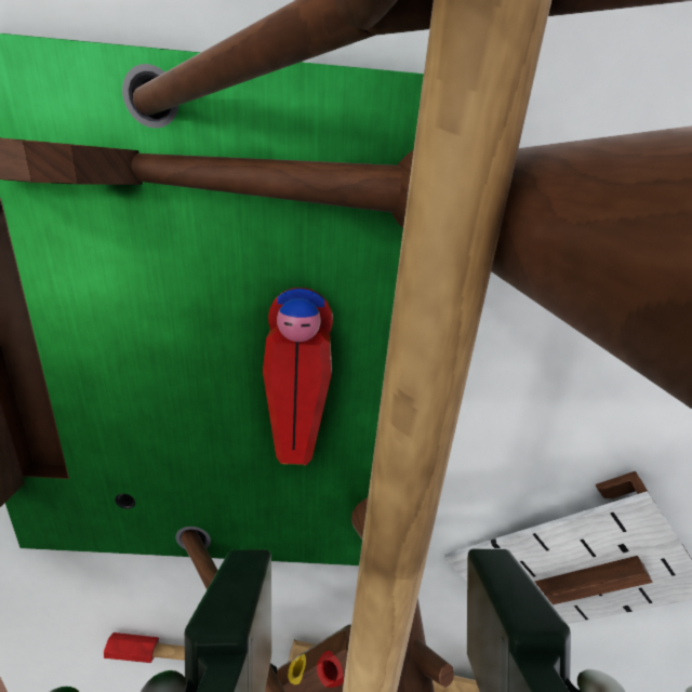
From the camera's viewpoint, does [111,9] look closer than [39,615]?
Yes

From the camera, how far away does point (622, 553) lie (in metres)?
0.23

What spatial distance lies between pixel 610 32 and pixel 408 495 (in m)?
0.19

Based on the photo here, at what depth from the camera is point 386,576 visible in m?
0.08

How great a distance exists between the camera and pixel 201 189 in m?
0.16

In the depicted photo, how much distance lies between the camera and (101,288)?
17.4 centimetres

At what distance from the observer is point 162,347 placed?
0.19m

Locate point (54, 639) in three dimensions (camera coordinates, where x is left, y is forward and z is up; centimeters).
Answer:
(21.0, 29.2, -21.1)

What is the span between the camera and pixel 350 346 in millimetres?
186

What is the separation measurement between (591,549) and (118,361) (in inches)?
10.74

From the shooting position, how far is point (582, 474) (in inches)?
9.22

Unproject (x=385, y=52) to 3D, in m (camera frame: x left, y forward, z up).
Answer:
(-0.015, 0.153, 0.111)

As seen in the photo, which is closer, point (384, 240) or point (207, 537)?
point (384, 240)

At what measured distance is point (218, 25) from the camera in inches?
5.90

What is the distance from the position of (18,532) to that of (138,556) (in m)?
0.07

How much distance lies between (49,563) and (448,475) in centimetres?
26.0

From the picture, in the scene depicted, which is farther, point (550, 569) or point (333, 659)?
point (550, 569)
